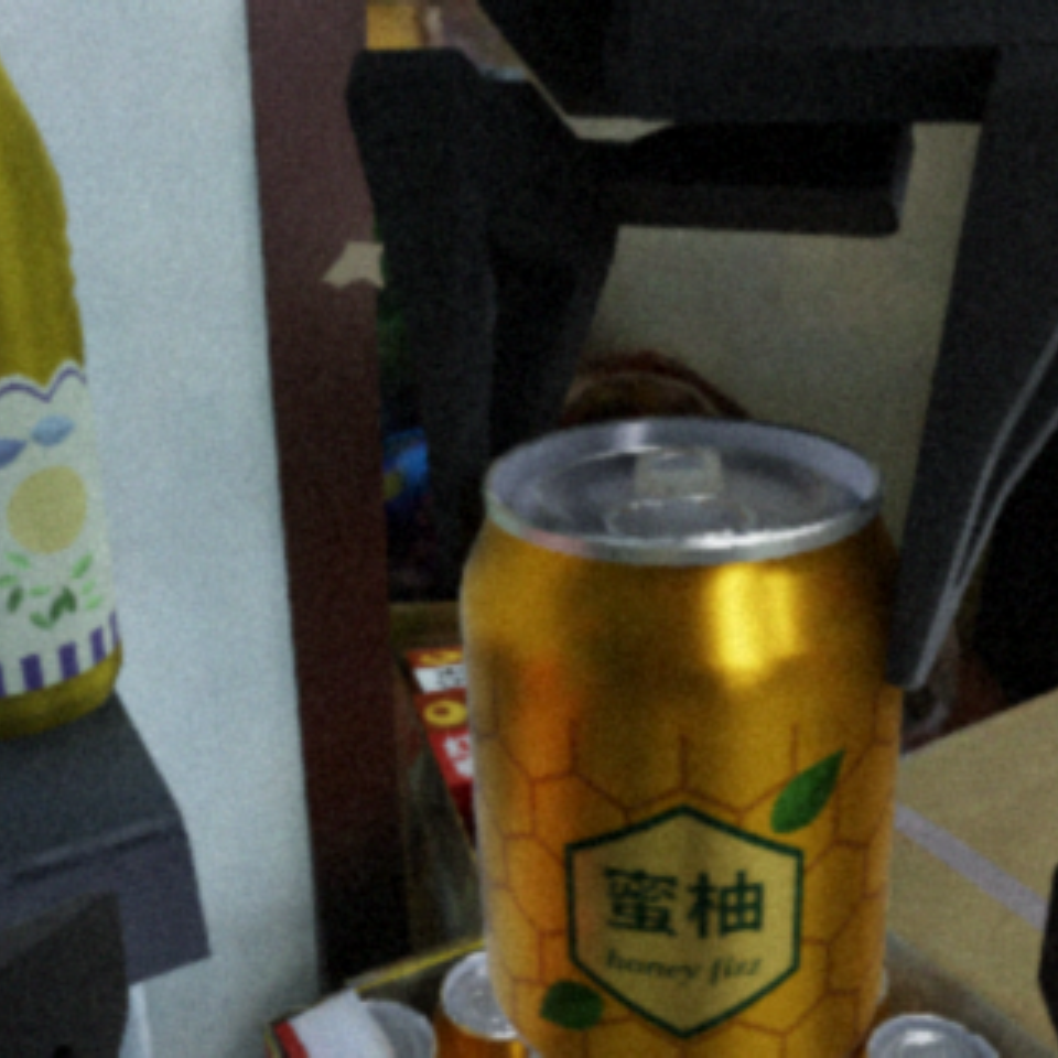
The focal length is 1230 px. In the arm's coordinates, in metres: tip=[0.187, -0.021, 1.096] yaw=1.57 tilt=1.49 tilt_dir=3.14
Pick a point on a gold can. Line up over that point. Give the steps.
Gold can: pixel (702, 659)
Where the gripper would land: below the image
Error right in the image ≈ 0.017 m
Error up in the image ≈ 0.040 m
Image right, in the arm's axes = (cos(yaw), sin(yaw)) = (cos(1.57), sin(1.57)) = (0.001, 1.000)
Image up, in the arm's axes = (-sin(yaw), cos(yaw)) = (-1.000, 0.001)
Move = error right * image right + error up * image up = 0.017 * (0.001, 1.000) + 0.040 * (-1.000, 0.001) = (-0.040, 0.017) m
Goal = tip + move = (0.187, -0.021) + (-0.040, 0.017) = (0.147, -0.004) m
Length of the move = sqrt((-0.040)^2 + 0.017^2) = 0.043 m
Lined up to begin with (within 0.02 m)? 0.043 >= 0.02, so no
